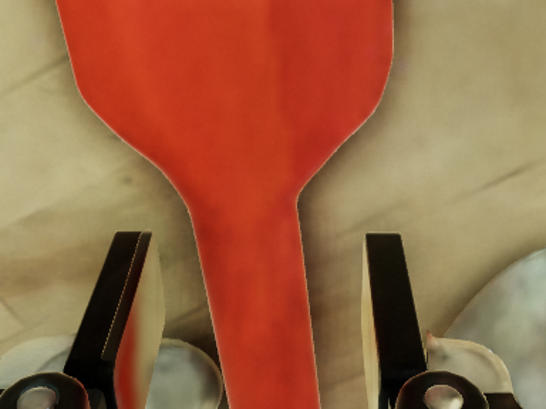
**Is point <235, 155> or is point <27, 401> the farther one from the camera?**
point <235, 155>

**Point <393, 402> or point <222, 385>: which one is farther away from the camera?**
point <222, 385>

**Could you estimate how far point <393, 365> is from the camera in cm? Just the number.**
10.5

**Could you work out the distance between point <222, 385> and point <467, 368> in cm? Just the number.**
7.4

**What depth would a depth sensor at the camera report for point <467, 368> in cm? Just the number.**
10.8

**Tell me the distance from the viewpoint to point <64, 361>. [cm] Just the number.**
11.2

**how far away is point <64, 361> from point <235, 155>
[cm] Just the number.**
4.5

